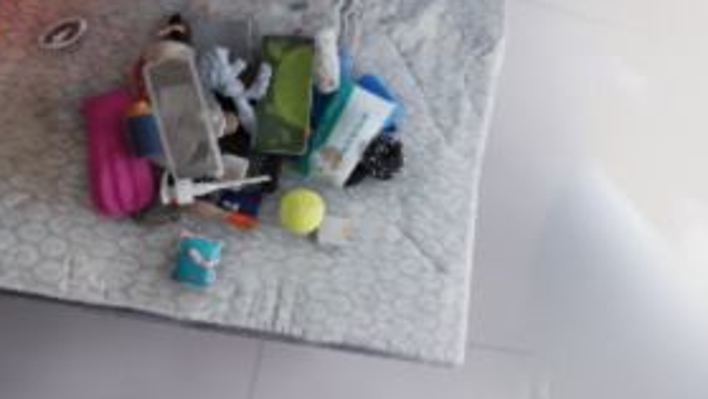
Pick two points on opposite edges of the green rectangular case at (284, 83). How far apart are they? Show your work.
True size ≈ 15.0 cm
Opposite edges: (278, 152), (289, 35)
Size in the image = √((289 - 278)² + (152 - 35)²) = 118 px
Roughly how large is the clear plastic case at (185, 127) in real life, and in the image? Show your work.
True size ≈ 15.4 cm
Opposite edges: (165, 55), (200, 177)
Size in the image = √((200 - 165)² + (177 - 55)²) = 127 px
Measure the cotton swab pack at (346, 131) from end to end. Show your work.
True size ≈ 12.9 cm
Opposite edges: (322, 180), (367, 91)
Size in the image = √((367 - 322)² + (180 - 91)²) = 100 px
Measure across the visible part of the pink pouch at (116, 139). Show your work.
True size ≈ 15.0 cm
Opposite edges: (113, 91), (123, 213)
Size in the image = √((123 - 113)² + (213 - 91)²) = 122 px
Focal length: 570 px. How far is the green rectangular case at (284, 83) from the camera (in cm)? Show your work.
Distance = focal length · true size / size in the image = 570 · 15.0 / 118 = 72.5 cm
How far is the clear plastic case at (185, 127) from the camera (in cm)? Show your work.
Distance = focal length · true size / size in the image = 570 · 15.4 / 127 = 69.1 cm
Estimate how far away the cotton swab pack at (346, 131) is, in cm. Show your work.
Distance = focal length · true size / size in the image = 570 · 12.9 / 100 = 73.5 cm
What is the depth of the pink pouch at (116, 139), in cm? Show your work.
Distance = focal length · true size / size in the image = 570 · 15.0 / 122 = 70.1 cm
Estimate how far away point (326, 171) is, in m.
0.725
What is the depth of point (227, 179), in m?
0.708
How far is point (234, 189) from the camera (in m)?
0.710
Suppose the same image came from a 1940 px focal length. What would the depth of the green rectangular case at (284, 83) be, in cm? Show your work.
Distance = focal length · true size / size in the image = 1940 · 15.0 / 118 = 246.6 cm
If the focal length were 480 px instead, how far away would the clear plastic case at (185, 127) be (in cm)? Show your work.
Distance = focal length · true size / size in the image = 480 · 15.4 / 127 = 58.2 cm
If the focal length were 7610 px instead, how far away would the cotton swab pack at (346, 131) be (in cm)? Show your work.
Distance = focal length · true size / size in the image = 7610 · 12.9 / 100 = 981.7 cm
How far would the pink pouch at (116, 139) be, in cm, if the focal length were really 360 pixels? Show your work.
Distance = focal length · true size / size in the image = 360 · 15.0 / 122 = 44.3 cm
